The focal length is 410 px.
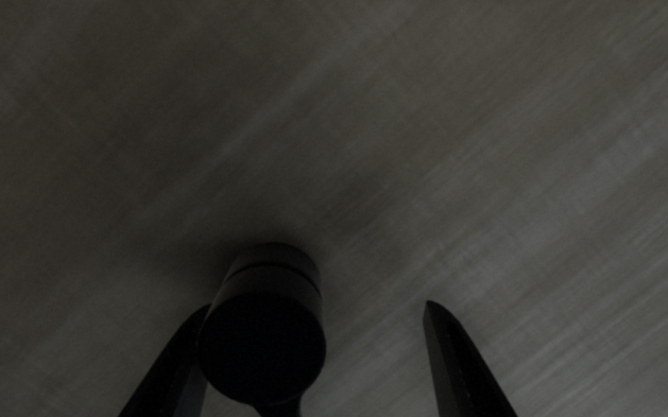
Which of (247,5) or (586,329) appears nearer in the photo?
(247,5)

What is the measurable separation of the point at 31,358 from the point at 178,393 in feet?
0.251

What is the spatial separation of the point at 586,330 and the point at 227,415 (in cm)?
12.7

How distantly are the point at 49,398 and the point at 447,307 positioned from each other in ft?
0.445

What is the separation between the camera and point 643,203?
0.131 meters

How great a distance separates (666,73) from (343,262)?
0.361ft

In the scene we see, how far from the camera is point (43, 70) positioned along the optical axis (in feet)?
0.366

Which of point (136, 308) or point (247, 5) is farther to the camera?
point (136, 308)

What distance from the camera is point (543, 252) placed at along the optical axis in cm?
13.3

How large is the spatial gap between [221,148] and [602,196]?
0.118 metres

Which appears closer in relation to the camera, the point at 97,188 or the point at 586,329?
the point at 97,188

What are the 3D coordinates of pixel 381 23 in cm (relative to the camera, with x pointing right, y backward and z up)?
(1.3, -11.3, 5.1)

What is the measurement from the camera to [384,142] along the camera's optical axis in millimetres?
122

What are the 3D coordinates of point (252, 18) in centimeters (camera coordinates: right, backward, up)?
(-2.2, -11.1, 5.1)

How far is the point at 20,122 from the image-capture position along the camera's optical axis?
0.115 meters

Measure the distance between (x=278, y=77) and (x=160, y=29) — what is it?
33 mm

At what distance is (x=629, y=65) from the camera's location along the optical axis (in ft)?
0.393

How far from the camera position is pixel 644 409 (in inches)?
5.98

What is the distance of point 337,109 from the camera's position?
0.389 feet

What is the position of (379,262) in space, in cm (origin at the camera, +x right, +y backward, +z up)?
(1.4, -13.1, -1.7)

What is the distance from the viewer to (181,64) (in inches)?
4.45
